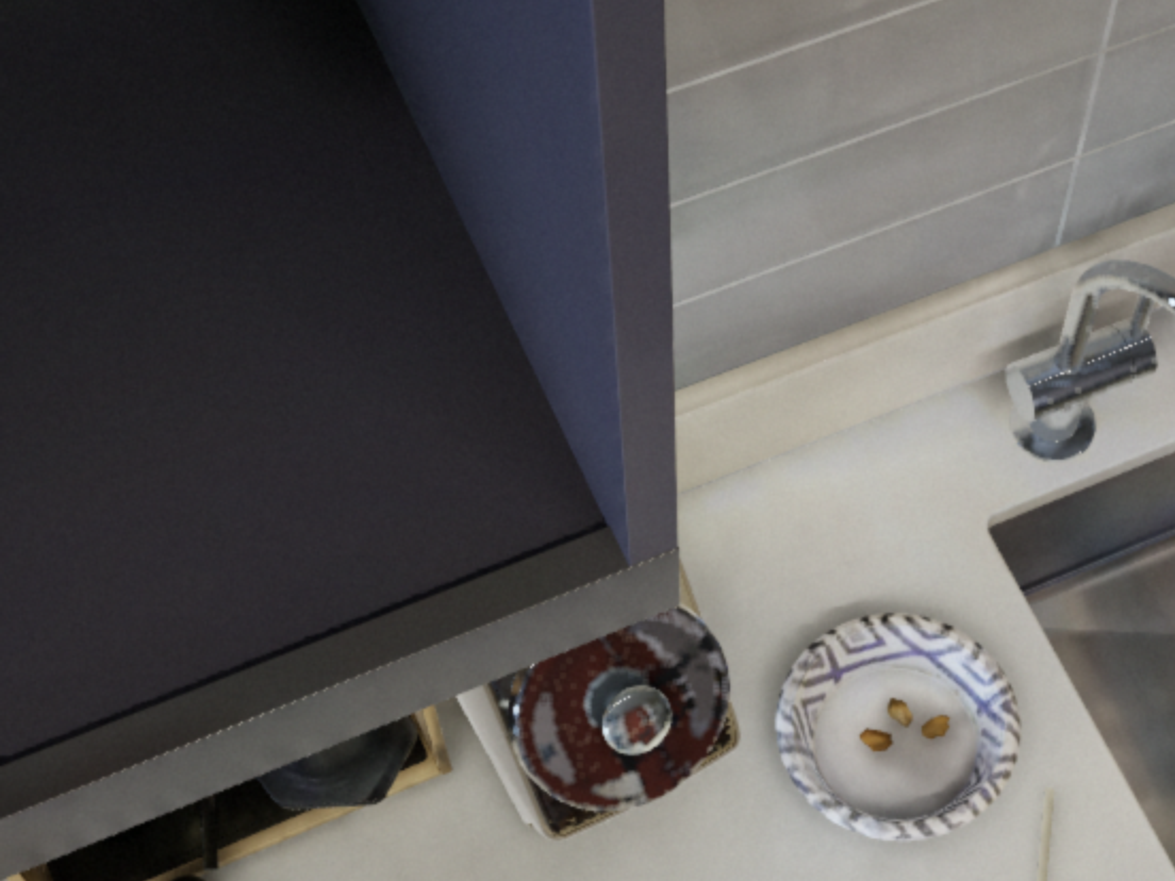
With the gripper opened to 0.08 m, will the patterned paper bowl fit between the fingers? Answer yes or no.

no

